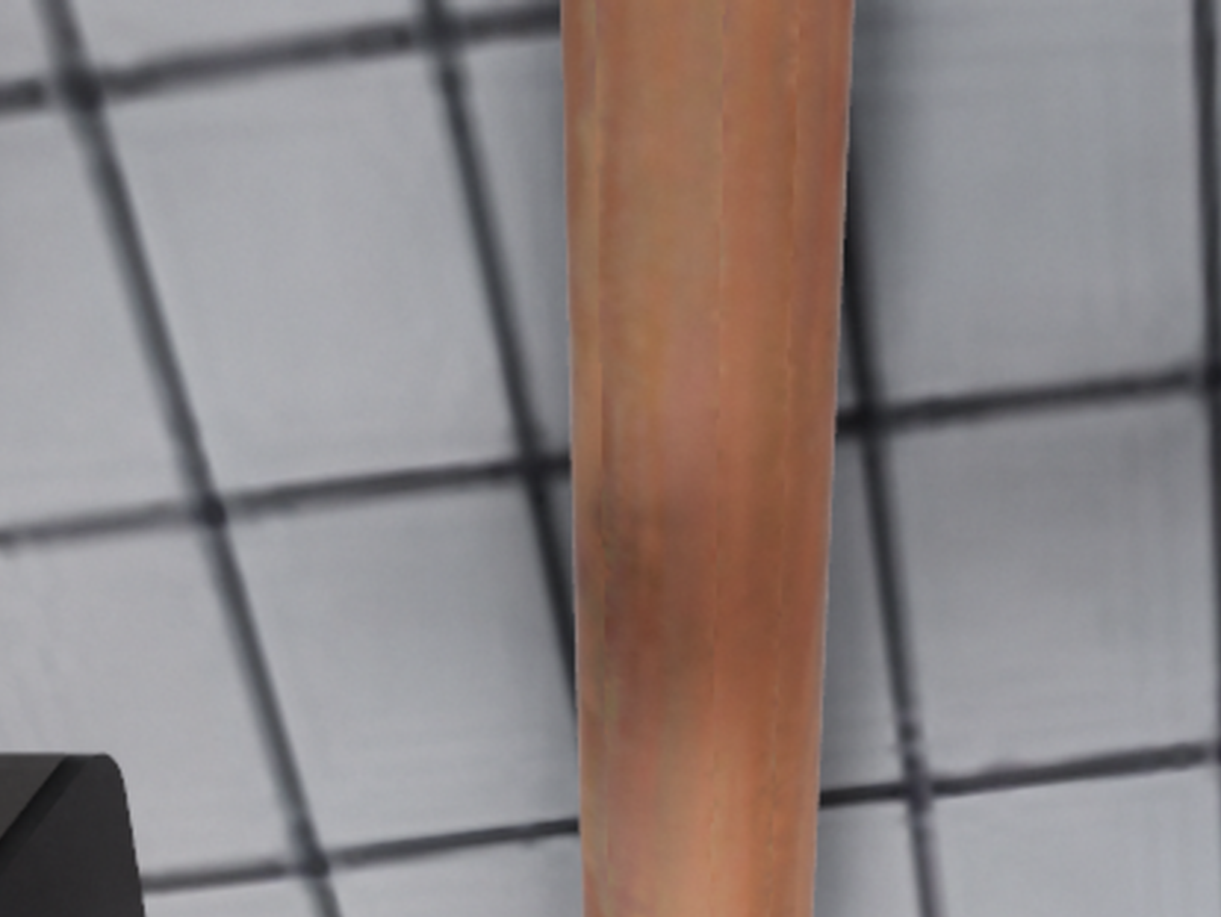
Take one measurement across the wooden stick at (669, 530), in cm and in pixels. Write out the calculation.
Real size ≈ 2.7 cm
Edge pixels: (572, 530), (831, 530)
Apparent size = 831 − 572 = 259 px
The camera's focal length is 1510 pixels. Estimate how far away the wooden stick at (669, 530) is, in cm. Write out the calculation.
Distance = focal length × real size ÷ apparent size = 1510 × 2.7 ÷ 259 = 15.7 cm
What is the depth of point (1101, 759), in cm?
18.7
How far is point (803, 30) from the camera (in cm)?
13.2
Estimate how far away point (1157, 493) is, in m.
0.174
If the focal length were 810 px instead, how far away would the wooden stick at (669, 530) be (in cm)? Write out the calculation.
Distance = focal length × real size ÷ apparent size = 810 × 2.7 ÷ 259 = 8.4 cm
